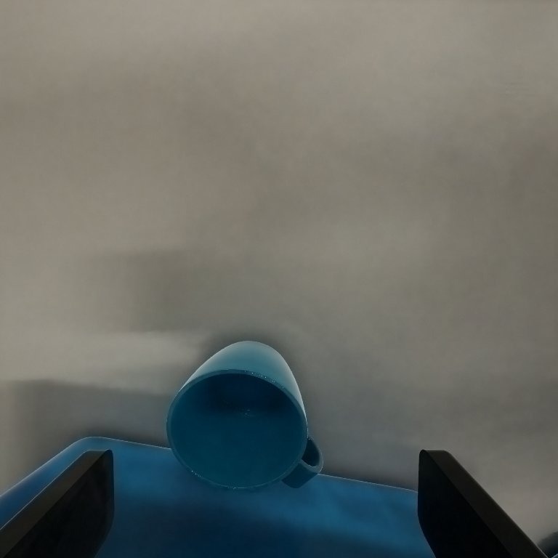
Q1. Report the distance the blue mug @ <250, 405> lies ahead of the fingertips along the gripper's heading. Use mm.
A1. It's 72 mm.

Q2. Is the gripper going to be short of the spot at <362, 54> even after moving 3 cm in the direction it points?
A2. yes

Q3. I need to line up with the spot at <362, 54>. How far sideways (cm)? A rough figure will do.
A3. My estimate is 4 cm right.

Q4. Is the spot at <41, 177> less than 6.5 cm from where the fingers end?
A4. no

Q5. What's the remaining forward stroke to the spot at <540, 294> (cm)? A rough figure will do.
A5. About 6 cm along the axis.

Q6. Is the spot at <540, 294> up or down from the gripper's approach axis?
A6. In gripper coordinates, pointing straight at the spot at <540, 294> requires the gripper to move up.

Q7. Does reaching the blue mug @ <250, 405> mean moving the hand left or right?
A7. Should be left.

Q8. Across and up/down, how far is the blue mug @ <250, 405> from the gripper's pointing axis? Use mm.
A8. Move the gripper 13 mm left and 20 mm down.

